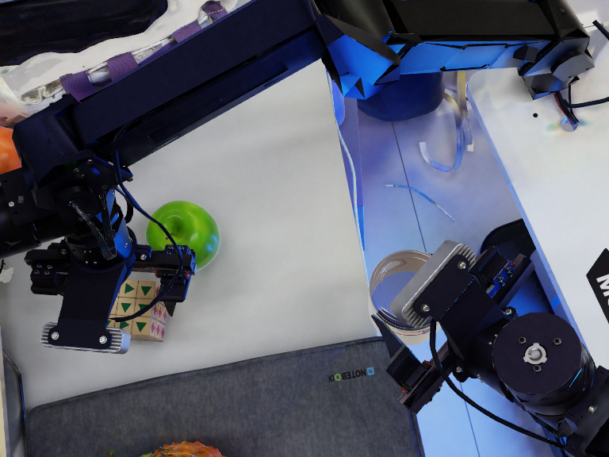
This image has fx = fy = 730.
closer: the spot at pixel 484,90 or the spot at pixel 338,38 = The spot at pixel 338,38
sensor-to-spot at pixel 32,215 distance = 0.594 metres
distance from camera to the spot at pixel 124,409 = 0.778 metres
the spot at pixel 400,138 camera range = 1.650 metres
